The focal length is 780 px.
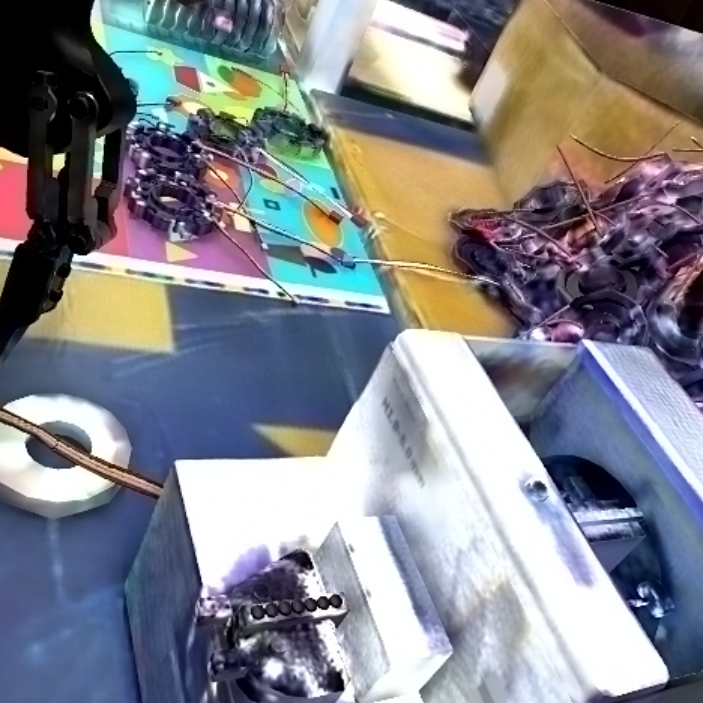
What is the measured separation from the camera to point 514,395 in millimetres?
304

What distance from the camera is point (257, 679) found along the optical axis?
20.9cm

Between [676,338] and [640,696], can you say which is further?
[676,338]

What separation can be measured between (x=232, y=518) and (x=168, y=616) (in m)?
0.038

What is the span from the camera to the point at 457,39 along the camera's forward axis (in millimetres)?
1064

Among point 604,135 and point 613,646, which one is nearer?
point 613,646

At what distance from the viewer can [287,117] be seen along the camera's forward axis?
682mm

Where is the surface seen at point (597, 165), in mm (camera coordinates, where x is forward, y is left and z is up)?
(656, -211, 159)

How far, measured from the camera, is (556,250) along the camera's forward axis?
0.545 meters

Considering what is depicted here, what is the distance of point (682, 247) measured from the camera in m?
0.493

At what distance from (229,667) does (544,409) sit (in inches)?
6.43

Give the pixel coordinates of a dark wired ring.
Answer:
(464, 253)

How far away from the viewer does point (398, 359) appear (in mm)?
252

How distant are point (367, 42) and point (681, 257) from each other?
58.9 cm

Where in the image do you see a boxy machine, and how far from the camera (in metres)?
(470, 497), 0.217 metres

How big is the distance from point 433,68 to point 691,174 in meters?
0.532

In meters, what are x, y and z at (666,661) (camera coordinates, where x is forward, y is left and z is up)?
(0.257, -0.105, -0.103)

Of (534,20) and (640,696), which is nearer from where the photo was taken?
(640,696)

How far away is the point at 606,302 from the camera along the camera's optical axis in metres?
0.485
